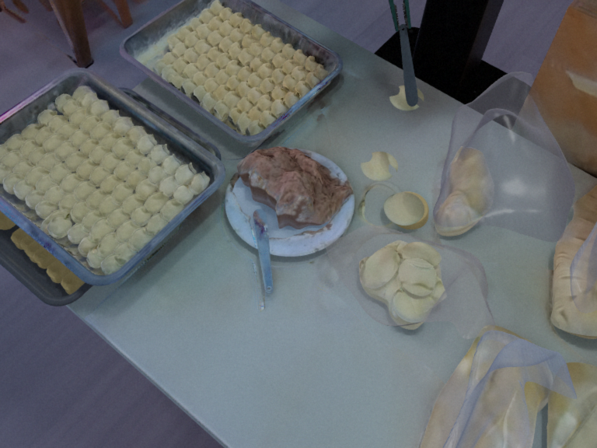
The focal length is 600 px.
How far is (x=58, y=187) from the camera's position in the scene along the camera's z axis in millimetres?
1004

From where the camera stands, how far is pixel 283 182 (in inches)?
39.57

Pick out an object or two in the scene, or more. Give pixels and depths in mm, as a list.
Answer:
- pink meat filling (272,176): 1024 mm
- dumpling rows (109,199): 992 mm
- grey filling spatula (413,92): 1162 mm
- clear bag (497,148): 1010 mm

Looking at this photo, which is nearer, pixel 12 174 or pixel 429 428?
pixel 429 428

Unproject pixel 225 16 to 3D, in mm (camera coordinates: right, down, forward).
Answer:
(-159, -449, 1293)

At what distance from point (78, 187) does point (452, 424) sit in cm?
69.6

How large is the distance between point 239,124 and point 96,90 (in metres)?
0.273

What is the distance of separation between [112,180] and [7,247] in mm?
215

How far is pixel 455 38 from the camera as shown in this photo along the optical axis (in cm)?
139.2

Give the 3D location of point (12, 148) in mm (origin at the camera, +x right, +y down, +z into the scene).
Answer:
(-500, -131, 1042)

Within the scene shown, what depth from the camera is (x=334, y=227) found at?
1.037 meters

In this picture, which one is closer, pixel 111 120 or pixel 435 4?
pixel 111 120

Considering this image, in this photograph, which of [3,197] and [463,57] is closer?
[3,197]

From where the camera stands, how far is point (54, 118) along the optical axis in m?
1.076

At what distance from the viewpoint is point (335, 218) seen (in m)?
1.050

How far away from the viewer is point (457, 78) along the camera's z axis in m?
1.477

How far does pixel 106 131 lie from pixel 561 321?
836 mm

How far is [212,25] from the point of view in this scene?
4.176 feet
